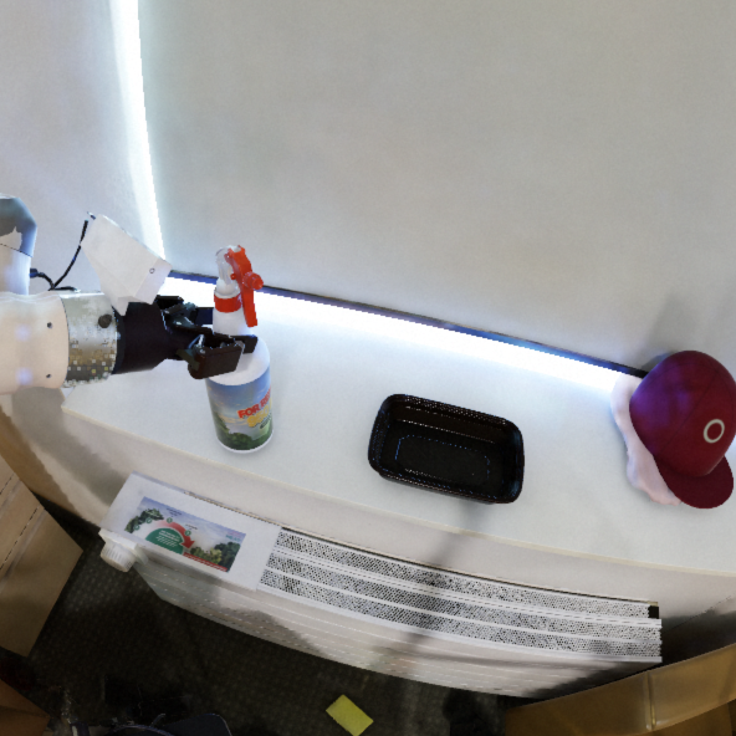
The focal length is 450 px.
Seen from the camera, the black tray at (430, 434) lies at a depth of six hundred seventy-nine millimetres.
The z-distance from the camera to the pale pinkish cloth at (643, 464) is six hundred forty-five millimetres.
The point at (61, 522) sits one thousand one hundred eighty-five millimetres from the camera.
